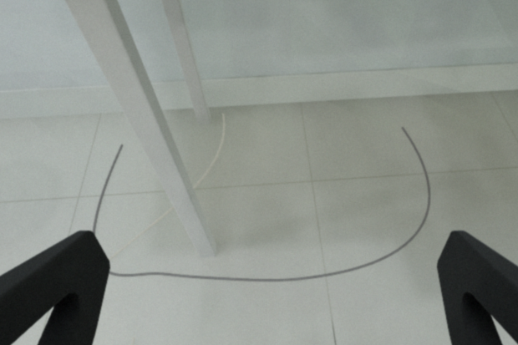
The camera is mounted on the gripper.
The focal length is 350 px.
The gap between the jaw tips and the spot at (100, 27) is about 37 centimeters.
Horizontally, the spot at (136, 93) is offset from the gripper to the left.
For the fingertips to be even with the spot at (136, 93), the arm must advance 34 centimeters.
